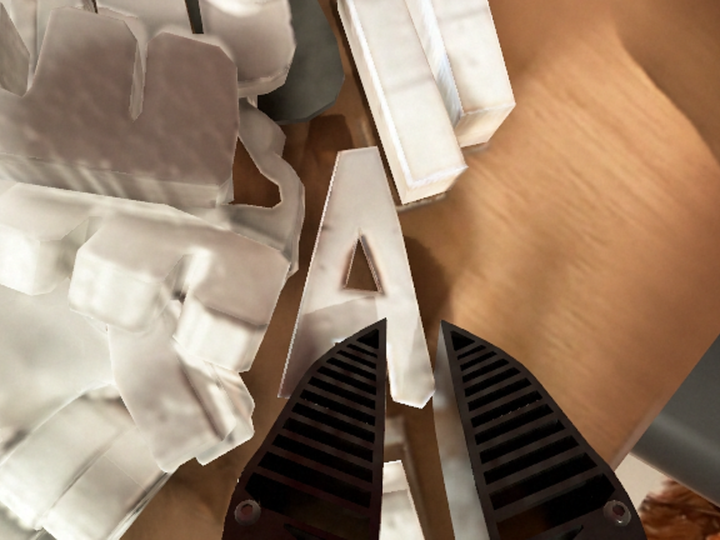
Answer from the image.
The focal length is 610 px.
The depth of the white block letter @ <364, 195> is thirteen centimetres.
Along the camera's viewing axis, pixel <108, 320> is thirteen centimetres out.
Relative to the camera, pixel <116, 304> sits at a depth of twelve centimetres.
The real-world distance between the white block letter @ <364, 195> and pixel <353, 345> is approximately four centimetres.
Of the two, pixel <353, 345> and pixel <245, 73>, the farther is pixel <245, 73>.
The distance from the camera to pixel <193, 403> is thirteen centimetres.
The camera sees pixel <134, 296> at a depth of twelve centimetres.
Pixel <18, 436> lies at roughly fourteen centimetres from the camera.
